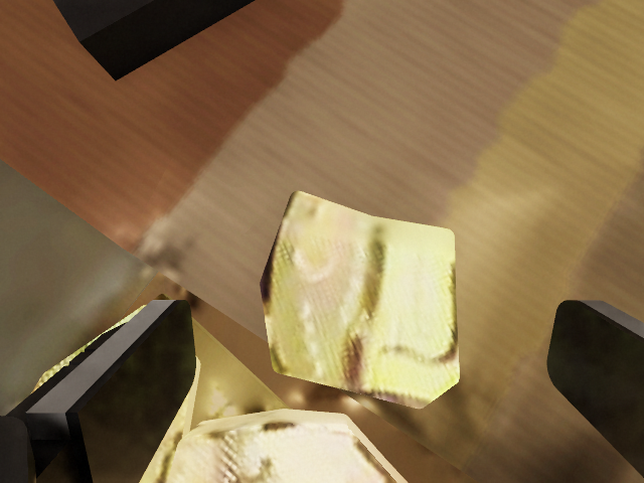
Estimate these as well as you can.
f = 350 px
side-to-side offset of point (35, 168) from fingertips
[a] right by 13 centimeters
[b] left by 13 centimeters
b
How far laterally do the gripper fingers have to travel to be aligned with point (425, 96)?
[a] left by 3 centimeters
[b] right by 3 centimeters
b
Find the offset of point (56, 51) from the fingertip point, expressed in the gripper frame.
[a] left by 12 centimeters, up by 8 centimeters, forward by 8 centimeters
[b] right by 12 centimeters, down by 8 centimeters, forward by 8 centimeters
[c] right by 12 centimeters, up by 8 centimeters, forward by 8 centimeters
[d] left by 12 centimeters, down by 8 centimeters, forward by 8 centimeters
a
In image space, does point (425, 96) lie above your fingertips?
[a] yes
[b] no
a
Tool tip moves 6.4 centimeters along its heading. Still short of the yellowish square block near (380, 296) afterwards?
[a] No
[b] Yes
a
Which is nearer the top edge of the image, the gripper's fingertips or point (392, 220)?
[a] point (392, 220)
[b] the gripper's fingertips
a
